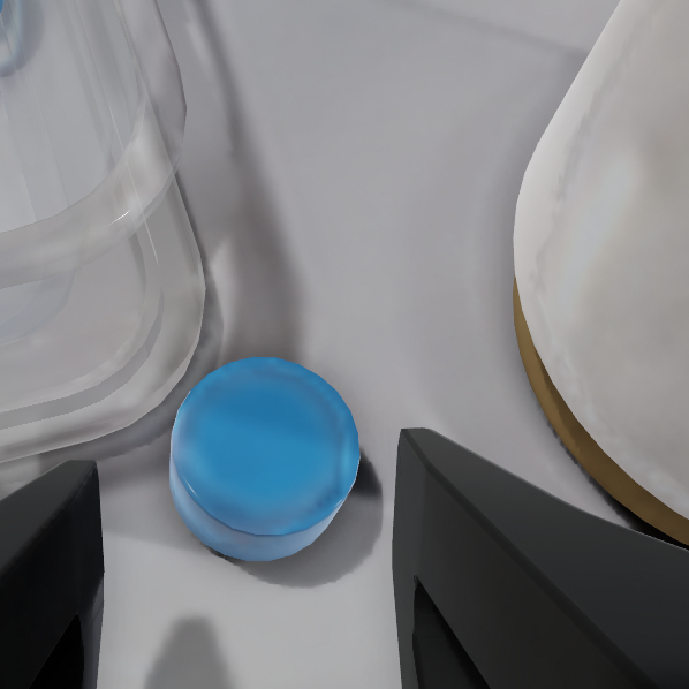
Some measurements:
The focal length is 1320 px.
- depth from camera for the short blue cylinder @ 249,423
Use a full sentence.
- The short blue cylinder @ 249,423 lies at roughly 5.4 inches from the camera.
- Are the camera and point 463,653 separated by more than 7 inches? Yes or no?
- no
- How far does point 425,203 lie from the point of view of this shot? Use a full sentence.
- From where the picture was taken, point 425,203 is about 6.5 inches away.
- So how far is the short blue cylinder @ 249,423 from point 366,438? Use a full sentence.
- A string stretched from the short blue cylinder @ 249,423 to point 366,438 would measure 0.8 inches.
- How far are point 220,461 and point 252,141 from each other? Use a full sentence.
- Point 220,461 and point 252,141 sit about 1.9 inches from each other.
- Is point 220,461 farther from the camera than point 252,141, or is it the other way around? Use a full sentence.
- Between point 220,461 and point 252,141, the object deeper in the scene is point 252,141.
- How far is point 341,634 from where the picture was taken? Use a full sentence.
- The distance from the camera to point 341,634 is 5.6 inches.
- Which of point 366,438 or point 599,91 is the shorter distance from the camera? Use a full sentence.
- In the depth comparison of point 366,438 and point 599,91, the closer one is point 599,91.
